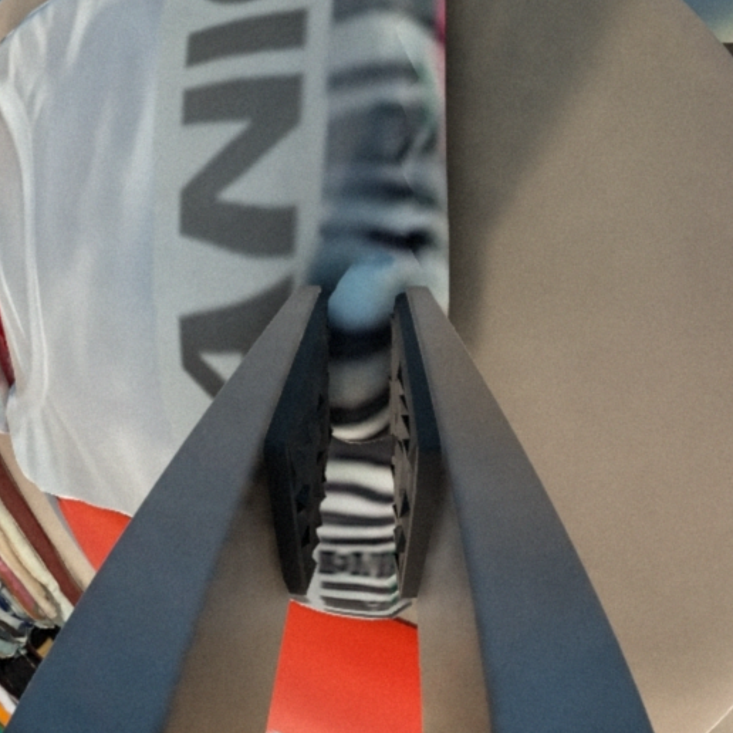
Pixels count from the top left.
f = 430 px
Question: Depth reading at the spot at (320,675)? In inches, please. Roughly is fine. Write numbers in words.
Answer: Eight inches.

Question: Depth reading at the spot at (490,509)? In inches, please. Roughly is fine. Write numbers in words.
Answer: One inch.

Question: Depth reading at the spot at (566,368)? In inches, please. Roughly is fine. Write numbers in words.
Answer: Four inches.

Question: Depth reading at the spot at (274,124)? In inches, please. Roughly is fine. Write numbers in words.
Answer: Three inches.

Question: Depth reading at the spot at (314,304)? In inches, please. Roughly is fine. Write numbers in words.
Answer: Three inches.

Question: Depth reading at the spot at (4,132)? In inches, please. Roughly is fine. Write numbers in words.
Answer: Four inches.

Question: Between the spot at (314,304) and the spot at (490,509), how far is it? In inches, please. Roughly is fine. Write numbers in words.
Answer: Two inches.

